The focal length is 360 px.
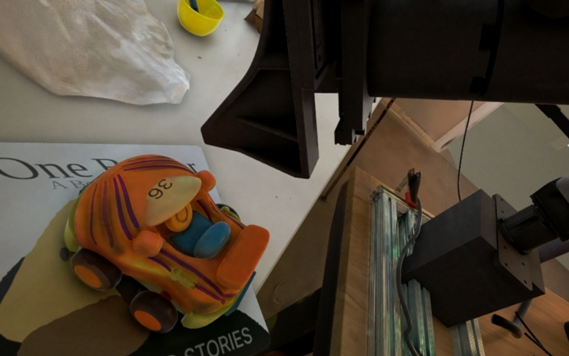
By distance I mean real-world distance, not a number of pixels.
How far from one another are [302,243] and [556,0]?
175.8 cm

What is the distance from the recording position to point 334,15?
174 millimetres

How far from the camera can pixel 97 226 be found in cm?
19.7

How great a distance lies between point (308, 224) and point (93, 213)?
1772 mm

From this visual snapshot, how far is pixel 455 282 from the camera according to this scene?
637 millimetres

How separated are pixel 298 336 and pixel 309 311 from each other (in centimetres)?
5.4

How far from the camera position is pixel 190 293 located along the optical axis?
211 millimetres

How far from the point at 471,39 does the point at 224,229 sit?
0.544ft

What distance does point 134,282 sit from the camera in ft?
0.778

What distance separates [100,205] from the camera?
0.658 ft

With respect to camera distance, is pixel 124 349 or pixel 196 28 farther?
pixel 196 28

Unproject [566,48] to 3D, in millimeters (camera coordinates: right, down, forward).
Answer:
(116, -53, 149)

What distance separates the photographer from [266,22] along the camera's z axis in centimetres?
15.0

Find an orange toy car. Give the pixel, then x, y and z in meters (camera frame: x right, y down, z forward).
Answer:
(199, 256), at (-0.051, 0.047, 0.217)

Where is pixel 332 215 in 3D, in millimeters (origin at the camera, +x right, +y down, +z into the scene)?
(276, 214, 2085)

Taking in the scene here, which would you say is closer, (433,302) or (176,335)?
(176,335)

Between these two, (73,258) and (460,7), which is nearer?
(460,7)

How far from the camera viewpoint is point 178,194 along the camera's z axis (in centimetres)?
21.5
